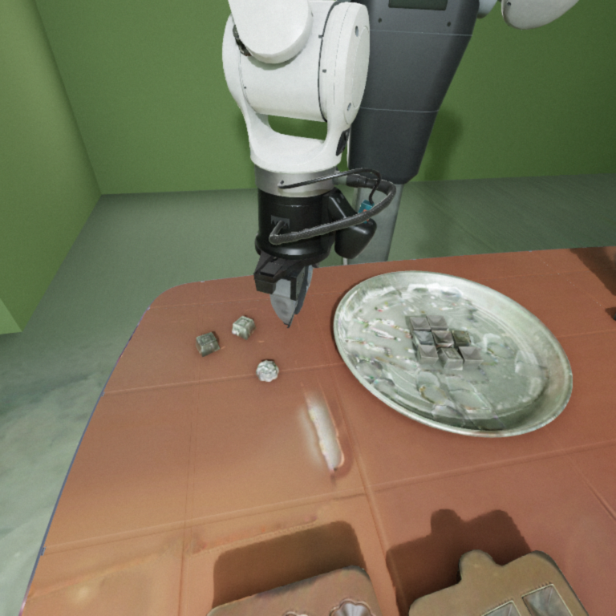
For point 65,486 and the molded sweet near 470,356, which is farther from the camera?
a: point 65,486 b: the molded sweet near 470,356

b

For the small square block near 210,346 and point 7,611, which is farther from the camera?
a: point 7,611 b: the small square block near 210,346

a

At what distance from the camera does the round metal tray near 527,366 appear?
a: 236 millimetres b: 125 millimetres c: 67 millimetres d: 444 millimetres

d

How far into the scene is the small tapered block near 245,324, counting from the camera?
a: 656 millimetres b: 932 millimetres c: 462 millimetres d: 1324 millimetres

c

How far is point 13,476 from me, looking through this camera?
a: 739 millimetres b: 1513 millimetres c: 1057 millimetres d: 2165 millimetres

c

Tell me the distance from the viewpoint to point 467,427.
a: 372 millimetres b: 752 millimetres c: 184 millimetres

a

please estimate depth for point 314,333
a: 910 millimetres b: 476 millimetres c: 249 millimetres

b

